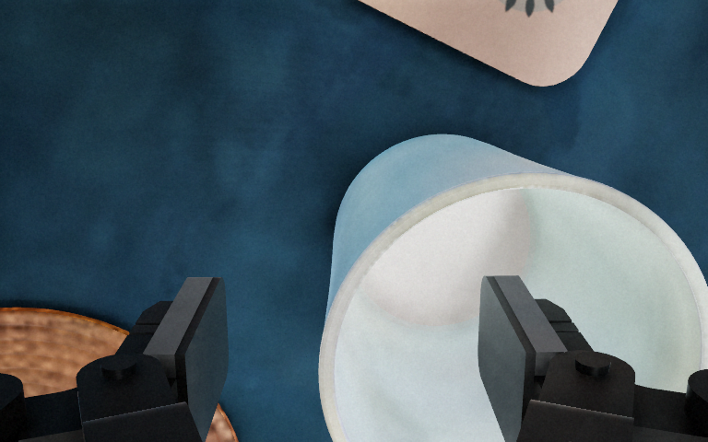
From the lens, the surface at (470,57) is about 23.3 cm away.
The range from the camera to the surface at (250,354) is 25.2 cm.
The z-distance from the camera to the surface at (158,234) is 24.1 cm.
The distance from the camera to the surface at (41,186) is 23.5 cm.
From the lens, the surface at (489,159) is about 16.5 cm away.
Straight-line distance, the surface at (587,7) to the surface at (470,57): 3.7 cm.
